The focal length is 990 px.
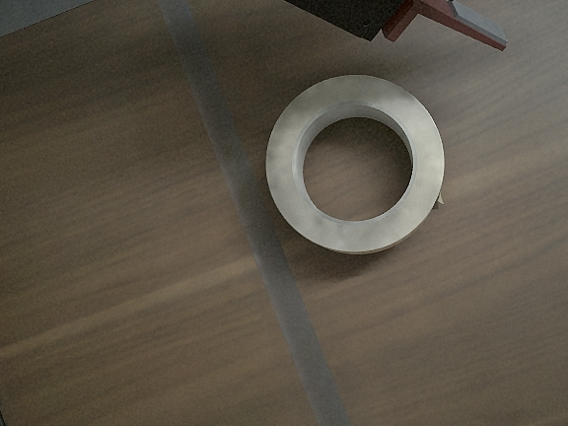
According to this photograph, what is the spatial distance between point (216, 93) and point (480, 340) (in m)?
0.254

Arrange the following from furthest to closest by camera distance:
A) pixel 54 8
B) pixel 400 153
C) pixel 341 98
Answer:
pixel 54 8 > pixel 400 153 > pixel 341 98

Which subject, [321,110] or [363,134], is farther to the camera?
[363,134]

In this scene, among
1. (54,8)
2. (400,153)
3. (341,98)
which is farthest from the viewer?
(54,8)

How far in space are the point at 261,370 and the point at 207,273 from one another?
3.06 inches

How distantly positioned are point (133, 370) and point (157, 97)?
19.5 centimetres

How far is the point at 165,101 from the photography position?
71.4 centimetres

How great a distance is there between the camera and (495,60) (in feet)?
2.262

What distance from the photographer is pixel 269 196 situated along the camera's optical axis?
0.701m

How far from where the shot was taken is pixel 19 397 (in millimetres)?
711

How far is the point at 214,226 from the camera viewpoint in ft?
2.309

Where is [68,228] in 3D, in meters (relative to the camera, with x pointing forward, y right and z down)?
(0.716, -0.155, 0.011)

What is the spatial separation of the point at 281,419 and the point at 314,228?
0.142 metres

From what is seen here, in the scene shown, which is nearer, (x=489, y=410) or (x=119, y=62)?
(x=489, y=410)

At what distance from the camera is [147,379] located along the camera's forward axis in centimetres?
70.2

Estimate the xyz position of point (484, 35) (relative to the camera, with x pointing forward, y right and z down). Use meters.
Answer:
(0.578, 0.117, -0.104)

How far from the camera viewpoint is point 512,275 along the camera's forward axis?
678 millimetres

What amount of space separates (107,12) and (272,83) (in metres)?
0.132

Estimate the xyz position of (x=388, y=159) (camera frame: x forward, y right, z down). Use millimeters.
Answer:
(693, 73, -38)

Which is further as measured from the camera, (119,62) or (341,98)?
(119,62)

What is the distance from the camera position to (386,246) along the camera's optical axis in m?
0.640

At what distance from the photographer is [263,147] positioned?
70.4 centimetres

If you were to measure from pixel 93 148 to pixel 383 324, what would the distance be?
0.796 feet
